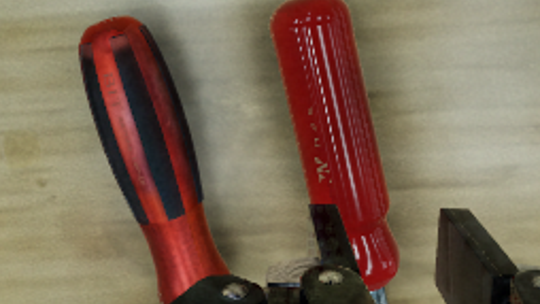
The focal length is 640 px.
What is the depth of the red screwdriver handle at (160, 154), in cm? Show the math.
Physical span ~ 2.9 cm
Opposite edges: (113, 170), (193, 144)
Span in the image = sqrt((193 - 113)**2 + (170 - 144)**2) = 84 px
Depth = focal length * physical span / span in the image = 640 * 2.9 / 84 = 22.1 cm
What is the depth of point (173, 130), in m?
0.215
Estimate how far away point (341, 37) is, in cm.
20.6
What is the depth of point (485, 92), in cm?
23.4
